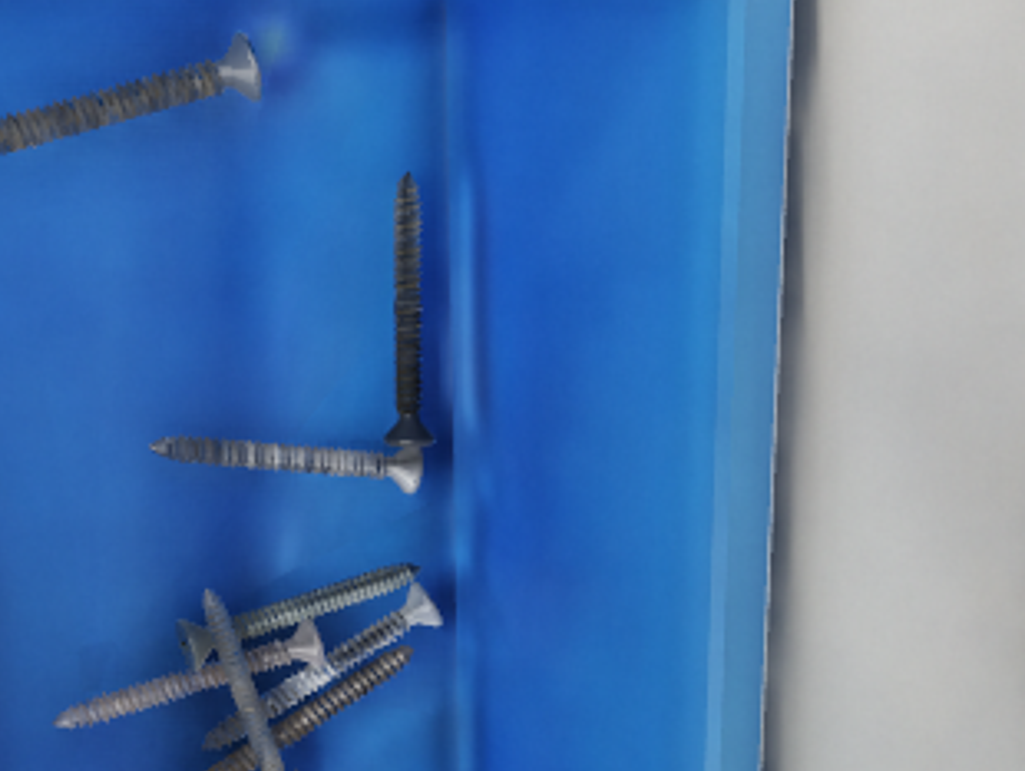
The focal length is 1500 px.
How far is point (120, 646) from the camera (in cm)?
16.0
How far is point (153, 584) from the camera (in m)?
0.160
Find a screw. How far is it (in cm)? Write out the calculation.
Location: (176, 689)
Opposite edges: (53, 723), (224, 669)
Apparent span = sqrt((224 - 53)**2 + (723 - 669)**2) = 179 px
Actual span ~ 1.9 cm
Depth = focal length * actual span / apparent span = 1500 * 1.9 / 179 = 15.9 cm
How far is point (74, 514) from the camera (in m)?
0.155
